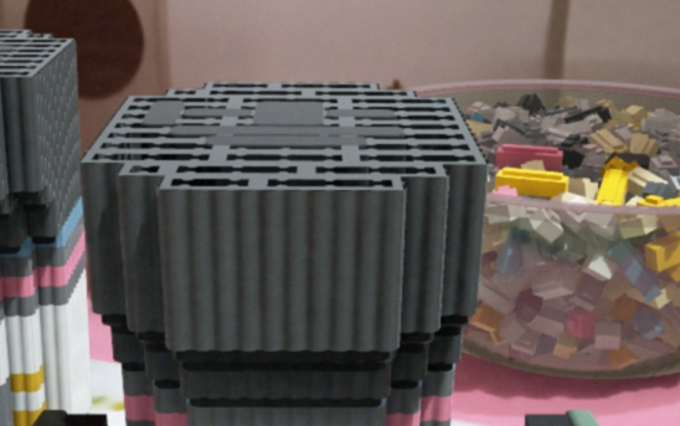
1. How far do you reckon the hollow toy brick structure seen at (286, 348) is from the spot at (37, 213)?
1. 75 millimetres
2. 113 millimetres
2. 113 millimetres
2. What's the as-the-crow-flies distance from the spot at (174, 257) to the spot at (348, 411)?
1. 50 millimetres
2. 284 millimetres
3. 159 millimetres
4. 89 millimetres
1. 50 millimetres
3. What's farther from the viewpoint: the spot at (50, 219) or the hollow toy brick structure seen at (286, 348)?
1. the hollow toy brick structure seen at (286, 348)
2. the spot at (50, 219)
2. the spot at (50, 219)
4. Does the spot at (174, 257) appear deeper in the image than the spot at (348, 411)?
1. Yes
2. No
2. No
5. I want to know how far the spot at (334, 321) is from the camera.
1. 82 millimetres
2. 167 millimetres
2. 167 millimetres
